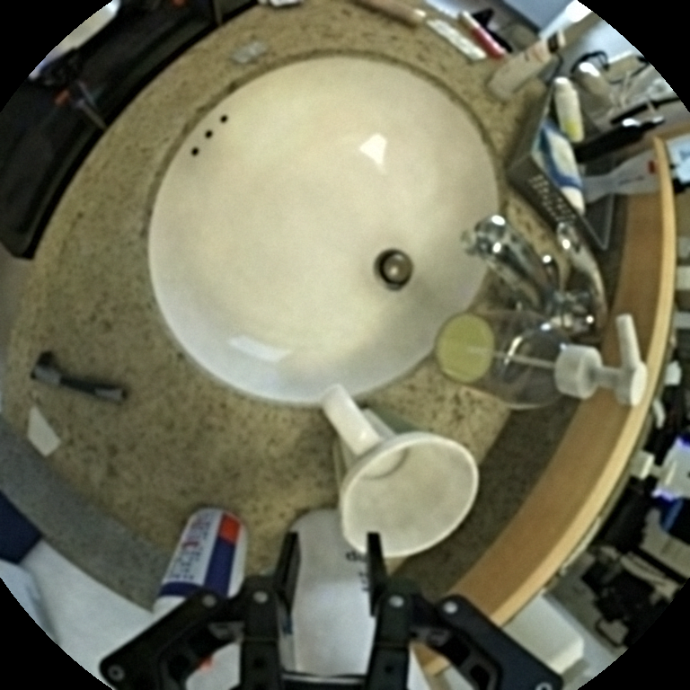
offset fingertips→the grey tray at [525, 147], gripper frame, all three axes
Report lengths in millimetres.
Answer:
205 mm right; 304 mm up; 134 mm forward
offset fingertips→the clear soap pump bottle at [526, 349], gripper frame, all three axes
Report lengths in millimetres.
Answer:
113 mm right; 92 mm up; 39 mm forward
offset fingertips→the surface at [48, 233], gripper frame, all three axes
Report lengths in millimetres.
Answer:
314 mm left; 212 mm up; 76 mm forward
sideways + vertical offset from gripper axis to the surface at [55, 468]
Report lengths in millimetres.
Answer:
340 mm left; 57 mm down
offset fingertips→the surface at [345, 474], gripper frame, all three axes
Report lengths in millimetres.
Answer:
6 mm right; 14 mm up; 48 mm forward
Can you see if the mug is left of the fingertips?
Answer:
No
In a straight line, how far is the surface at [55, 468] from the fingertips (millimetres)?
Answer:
351 mm
